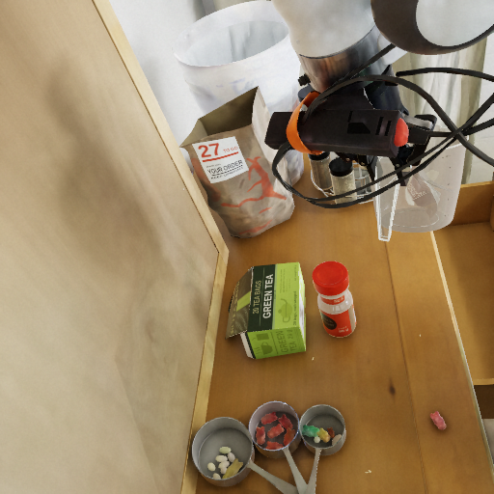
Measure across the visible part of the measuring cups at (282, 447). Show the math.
Real span ≈ 20.0 cm
Edges: (193, 441), (337, 451)
Span in pixels = sqrt((337 - 193)^2 + (451 - 441)^2) = 144 px
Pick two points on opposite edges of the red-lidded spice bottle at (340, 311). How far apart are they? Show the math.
Real span ≈ 5.1 cm
Edges: (321, 316), (353, 309)
Span in pixels = sqrt((353 - 321)^2 + (316 - 309)^2) = 33 px
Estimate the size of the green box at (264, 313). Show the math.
Real span ≈ 15.5 cm
Edges: (263, 265), (266, 357)
Span in pixels = sqrt((266 - 263)^2 + (357 - 265)^2) = 92 px
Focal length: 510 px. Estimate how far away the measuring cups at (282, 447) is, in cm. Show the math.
Depth = focal length * real span / span in pixels = 510 * 20.0 / 144 = 70.8 cm
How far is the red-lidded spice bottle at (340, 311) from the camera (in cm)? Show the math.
Depth = focal length * real span / span in pixels = 510 * 5.1 / 33 = 78.8 cm
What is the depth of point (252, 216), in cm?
94.8
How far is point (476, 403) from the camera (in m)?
0.693
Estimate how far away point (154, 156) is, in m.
0.744
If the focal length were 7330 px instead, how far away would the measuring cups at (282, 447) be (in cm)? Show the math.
Depth = focal length * real span / span in pixels = 7330 * 20.0 / 144 = 1018.1 cm
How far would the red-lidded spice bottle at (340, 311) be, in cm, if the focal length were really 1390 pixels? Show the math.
Depth = focal length * real span / span in pixels = 1390 * 5.1 / 33 = 214.8 cm
